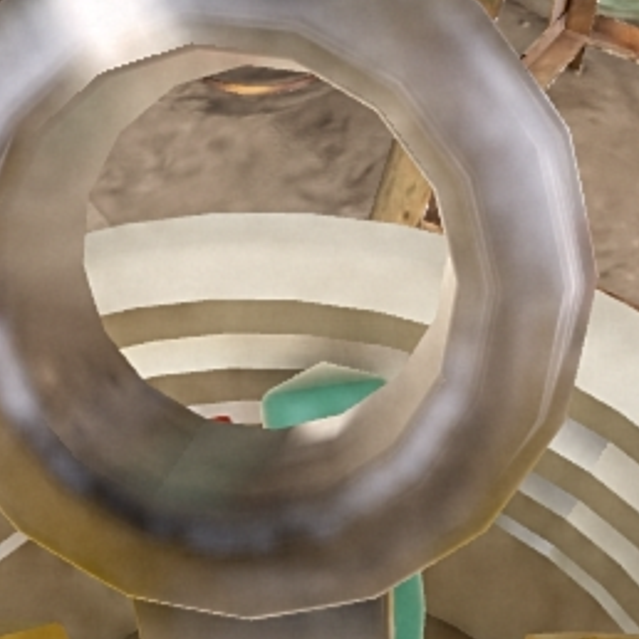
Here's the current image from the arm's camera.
**Question:** Depth order question: does the surface at <43, 565> come after the silver ring spanner @ <437, 454> going away from the camera? Answer yes or no.
**Answer:** Yes.

**Question:** How much extra distance from the camera does the surface at <172, 377> have compared with the surface at <338, 407>? A rough figure will do.
**Answer:** 3 cm more distance.

**Question:** Work out how much farther the surface at <528, 494> lies from the camera than the surface at <588, 263> does. A rough figure will do.
**Answer:** 14 cm more distance.

**Question:** What's the length of the vector from the surface at <172, 377> to the surface at <588, 263>? A rough figure will do.
**Answer:** That's roughly 16 cm.

